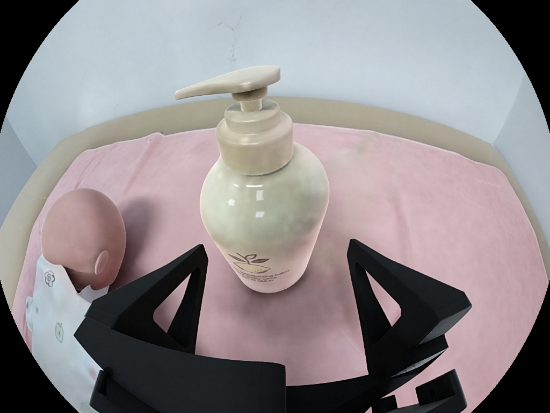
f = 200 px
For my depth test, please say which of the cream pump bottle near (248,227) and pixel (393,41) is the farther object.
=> pixel (393,41)
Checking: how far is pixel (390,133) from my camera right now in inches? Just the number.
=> 13.4
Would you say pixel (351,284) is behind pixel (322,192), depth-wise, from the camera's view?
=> yes
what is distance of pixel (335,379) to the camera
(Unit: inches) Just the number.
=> 4.7
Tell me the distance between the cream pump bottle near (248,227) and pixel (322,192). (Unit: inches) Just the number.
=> 1.6
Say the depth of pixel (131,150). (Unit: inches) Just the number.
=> 13.9
